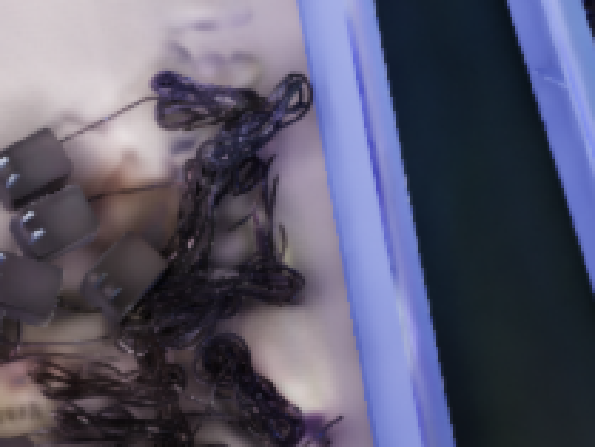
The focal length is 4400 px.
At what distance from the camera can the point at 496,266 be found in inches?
110.47

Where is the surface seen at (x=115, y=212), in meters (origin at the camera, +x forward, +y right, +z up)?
(2.758, -0.114, 0.007)

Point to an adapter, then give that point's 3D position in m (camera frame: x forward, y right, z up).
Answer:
(29, 169), at (2.727, -0.166, 0.034)

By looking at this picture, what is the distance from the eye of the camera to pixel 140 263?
272.2 cm

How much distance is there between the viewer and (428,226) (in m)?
2.805

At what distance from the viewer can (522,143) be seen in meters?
2.837

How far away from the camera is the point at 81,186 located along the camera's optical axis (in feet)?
9.053

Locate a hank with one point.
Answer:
(297, 419)

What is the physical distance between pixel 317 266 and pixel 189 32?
0.173 metres

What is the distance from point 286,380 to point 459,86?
237mm

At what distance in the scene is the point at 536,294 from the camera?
2805mm

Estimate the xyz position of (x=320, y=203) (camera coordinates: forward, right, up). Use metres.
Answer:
(2.789, 0.014, 0.013)

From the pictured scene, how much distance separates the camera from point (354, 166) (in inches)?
108.40

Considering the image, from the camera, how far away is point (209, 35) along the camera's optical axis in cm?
281.1
